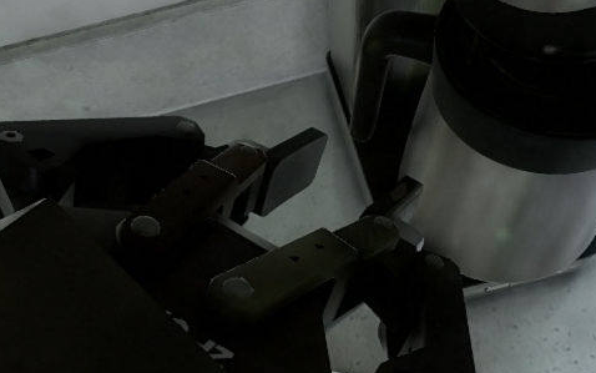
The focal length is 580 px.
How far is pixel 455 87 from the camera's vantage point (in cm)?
30.9

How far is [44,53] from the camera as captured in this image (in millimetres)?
489

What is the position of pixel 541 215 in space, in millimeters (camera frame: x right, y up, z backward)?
(146, -18, -343)

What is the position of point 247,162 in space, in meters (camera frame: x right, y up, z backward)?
(-0.014, 0.006, -0.169)

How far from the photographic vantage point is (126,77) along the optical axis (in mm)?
532

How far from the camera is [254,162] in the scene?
0.170 m

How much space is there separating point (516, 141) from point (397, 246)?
0.546 feet

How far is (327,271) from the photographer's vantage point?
131 millimetres

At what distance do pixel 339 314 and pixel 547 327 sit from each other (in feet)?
1.158

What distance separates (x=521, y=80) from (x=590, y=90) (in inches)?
1.32

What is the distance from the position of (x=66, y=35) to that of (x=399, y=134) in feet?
0.935

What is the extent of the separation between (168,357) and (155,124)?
0.102m

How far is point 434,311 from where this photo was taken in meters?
0.132

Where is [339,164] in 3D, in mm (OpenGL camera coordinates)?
(39, 18, -539)

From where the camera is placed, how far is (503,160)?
31.8cm

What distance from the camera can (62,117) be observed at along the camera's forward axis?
21.65 inches

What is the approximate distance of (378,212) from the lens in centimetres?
17.0
